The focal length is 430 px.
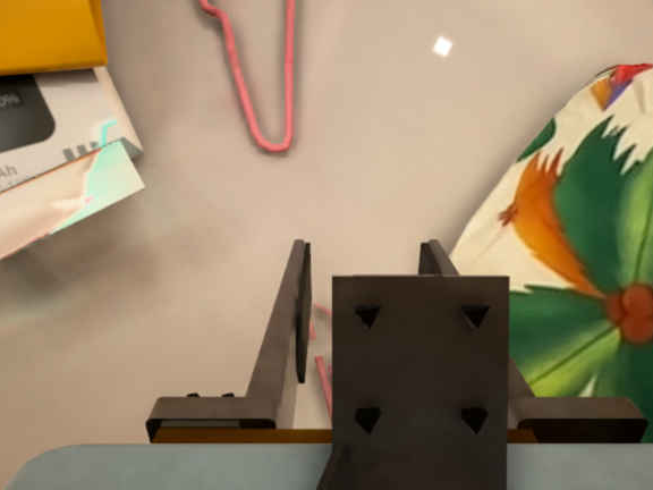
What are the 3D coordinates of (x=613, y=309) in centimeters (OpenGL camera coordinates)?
(12.6, -2.8, -18.6)

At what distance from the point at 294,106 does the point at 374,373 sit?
22.0 centimetres

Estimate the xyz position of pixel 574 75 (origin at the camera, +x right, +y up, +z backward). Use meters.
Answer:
(0.158, 0.108, -0.271)

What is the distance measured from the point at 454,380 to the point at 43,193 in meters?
0.215

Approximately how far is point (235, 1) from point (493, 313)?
26.2 centimetres

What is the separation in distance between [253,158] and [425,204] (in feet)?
0.350

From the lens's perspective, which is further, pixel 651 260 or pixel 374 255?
pixel 374 255

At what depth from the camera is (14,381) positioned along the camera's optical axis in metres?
0.238

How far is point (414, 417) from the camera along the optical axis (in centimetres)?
6.6

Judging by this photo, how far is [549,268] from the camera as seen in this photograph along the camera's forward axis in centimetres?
20.8

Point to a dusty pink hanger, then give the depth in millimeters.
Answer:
(317, 361), 239 millimeters

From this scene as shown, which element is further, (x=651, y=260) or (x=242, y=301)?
(x=242, y=301)

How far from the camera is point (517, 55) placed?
0.885 ft

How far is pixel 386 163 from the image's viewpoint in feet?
0.852

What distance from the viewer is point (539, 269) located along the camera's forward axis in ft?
0.687

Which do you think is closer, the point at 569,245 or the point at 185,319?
the point at 569,245

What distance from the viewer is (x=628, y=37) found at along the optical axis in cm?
27.6

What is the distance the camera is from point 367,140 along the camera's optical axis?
26.0cm
